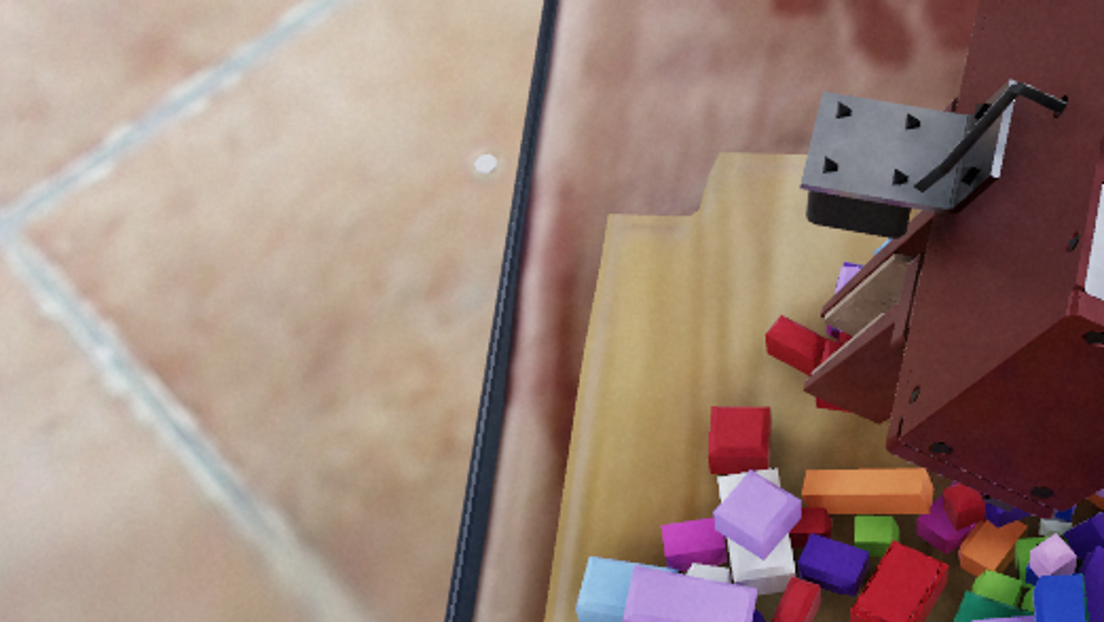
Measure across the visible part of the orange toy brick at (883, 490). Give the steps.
Real size: about 3.4 cm
Endpoints: (802, 490), (932, 490)
Size in the image = 932 - 802 = 130 px
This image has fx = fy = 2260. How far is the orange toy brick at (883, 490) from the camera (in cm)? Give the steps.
Depth = focal length * real size / size in the image = 2260 * 3.4 / 130 = 59.1 cm
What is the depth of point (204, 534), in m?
1.22
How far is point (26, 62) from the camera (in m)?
1.42
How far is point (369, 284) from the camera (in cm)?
128.4
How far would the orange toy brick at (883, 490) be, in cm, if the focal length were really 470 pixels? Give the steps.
Depth = focal length * real size / size in the image = 470 * 3.4 / 130 = 12.3 cm
